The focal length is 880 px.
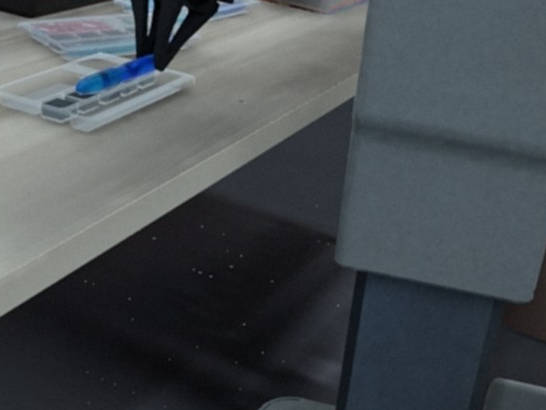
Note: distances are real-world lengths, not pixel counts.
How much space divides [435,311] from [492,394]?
1.161ft

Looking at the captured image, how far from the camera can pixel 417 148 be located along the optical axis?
0.635 m

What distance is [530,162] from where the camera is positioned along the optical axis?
2.018ft

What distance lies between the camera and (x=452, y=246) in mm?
658

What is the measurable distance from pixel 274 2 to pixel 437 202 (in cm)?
56.4

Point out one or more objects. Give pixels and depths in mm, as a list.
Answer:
- blue pen (137, 65): 716 mm
- clear compartment tray (53, 86): 763 mm

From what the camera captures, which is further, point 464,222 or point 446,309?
point 446,309

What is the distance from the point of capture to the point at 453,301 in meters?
0.700

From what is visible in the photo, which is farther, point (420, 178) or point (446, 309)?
point (446, 309)

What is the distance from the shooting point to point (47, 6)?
96.3 centimetres

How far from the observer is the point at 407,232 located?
66.3 cm

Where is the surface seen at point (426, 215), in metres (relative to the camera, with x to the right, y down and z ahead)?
(0.114, 0.008, 0.654)

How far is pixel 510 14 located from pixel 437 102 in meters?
0.076

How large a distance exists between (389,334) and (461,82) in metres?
0.232

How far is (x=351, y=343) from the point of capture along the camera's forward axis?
74.5 centimetres

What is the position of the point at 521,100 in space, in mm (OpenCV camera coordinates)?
(168, -71, 592)

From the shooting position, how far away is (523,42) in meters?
0.577
